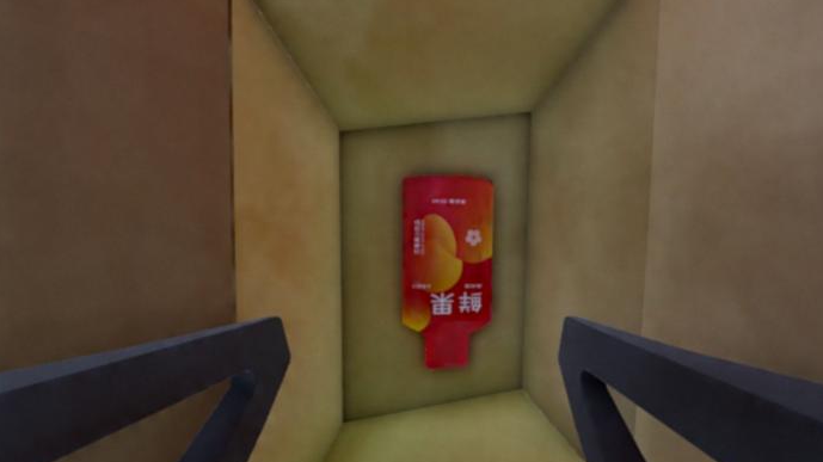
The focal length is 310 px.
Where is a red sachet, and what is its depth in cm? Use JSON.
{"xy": [434, 273], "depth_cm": 22.9}
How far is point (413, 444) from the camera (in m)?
0.20
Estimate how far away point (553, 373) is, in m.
0.20
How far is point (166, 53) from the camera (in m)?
0.09
